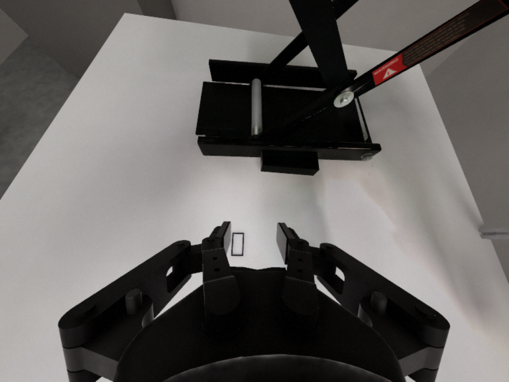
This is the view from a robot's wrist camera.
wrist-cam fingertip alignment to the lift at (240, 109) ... left 2.6 cm and up 20.4 cm
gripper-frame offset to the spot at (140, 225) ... left 20.1 cm, down 3.8 cm and forward 12.0 cm
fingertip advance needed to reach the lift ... 24.8 cm
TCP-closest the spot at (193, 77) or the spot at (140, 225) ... the spot at (140, 225)
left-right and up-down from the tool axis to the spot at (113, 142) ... left 29.6 cm and up 11.7 cm
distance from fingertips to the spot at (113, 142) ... 37.4 cm
